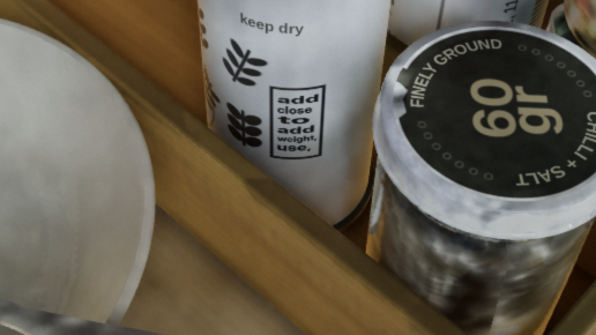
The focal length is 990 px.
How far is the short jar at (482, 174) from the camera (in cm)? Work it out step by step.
True size: about 5.4 cm
Edge pixels: (373, 117), (589, 230)
Size in pixels = sqrt((589 - 373)^2 + (230 - 117)^2) = 244 px
Depth = focal length * true size / size in pixels = 990 * 5.4 / 244 = 21.9 cm
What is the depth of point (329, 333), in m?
0.269
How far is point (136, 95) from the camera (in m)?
0.271
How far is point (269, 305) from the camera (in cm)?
29.0
